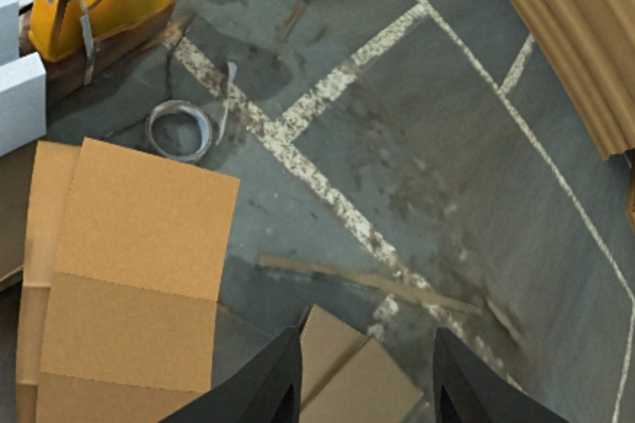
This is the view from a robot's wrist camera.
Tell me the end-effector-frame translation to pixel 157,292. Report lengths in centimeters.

left: 15.3 centimeters; down: 9.9 centimeters; forward: 16.1 centimeters

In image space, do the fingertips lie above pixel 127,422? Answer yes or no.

yes

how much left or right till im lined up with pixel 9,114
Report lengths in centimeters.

left: 34.6 centimeters

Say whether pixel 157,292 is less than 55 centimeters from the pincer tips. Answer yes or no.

yes

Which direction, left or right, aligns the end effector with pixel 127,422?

left

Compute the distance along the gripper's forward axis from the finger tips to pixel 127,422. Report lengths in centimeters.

8.2 centimeters

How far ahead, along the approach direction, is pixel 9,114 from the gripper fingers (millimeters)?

260 millimeters

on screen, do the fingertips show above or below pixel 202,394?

above

